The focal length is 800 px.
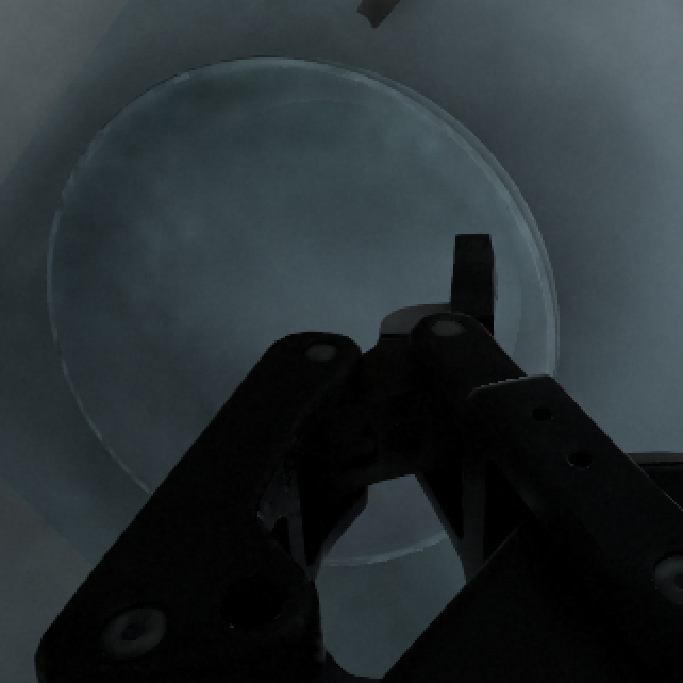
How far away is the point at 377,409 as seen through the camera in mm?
119

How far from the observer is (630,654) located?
0.073 meters

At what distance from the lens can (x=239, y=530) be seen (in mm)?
90

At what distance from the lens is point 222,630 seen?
0.079 meters
